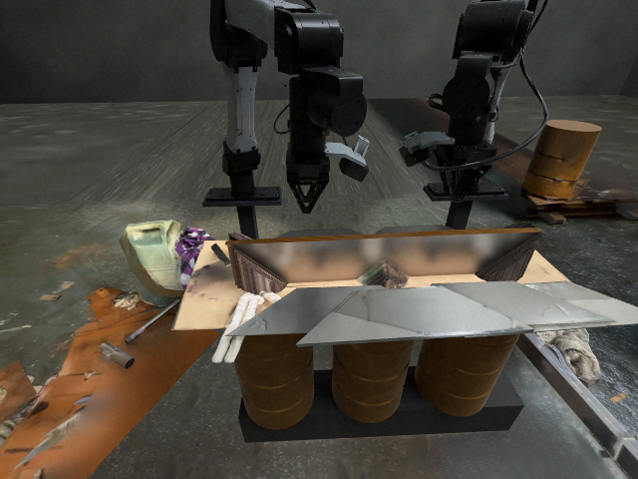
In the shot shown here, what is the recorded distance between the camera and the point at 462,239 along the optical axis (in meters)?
0.549

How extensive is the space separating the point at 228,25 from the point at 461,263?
601 millimetres

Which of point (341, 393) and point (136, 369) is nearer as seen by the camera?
point (341, 393)

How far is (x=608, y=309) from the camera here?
46.9 centimetres

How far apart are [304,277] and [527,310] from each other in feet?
1.155

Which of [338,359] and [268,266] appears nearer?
[268,266]

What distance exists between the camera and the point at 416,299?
0.477 m

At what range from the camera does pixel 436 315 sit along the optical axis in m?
0.450

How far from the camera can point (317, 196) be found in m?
0.531

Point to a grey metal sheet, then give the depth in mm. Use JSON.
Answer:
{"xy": [542, 306], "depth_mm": 467}

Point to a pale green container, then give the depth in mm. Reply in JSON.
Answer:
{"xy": [143, 238], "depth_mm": 1106}

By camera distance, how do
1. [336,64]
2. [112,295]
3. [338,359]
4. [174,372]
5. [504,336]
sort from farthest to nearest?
1. [112,295]
2. [174,372]
3. [338,359]
4. [504,336]
5. [336,64]

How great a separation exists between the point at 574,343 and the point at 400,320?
87.5 centimetres

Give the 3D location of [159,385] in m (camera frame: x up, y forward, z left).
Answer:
(-0.436, 0.939, 0.477)

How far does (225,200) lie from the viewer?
2.756ft

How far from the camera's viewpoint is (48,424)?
84.6 centimetres

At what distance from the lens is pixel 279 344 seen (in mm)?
571

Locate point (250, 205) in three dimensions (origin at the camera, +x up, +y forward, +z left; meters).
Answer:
(0.092, 0.845, 0.183)

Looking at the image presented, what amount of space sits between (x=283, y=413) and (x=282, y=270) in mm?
353
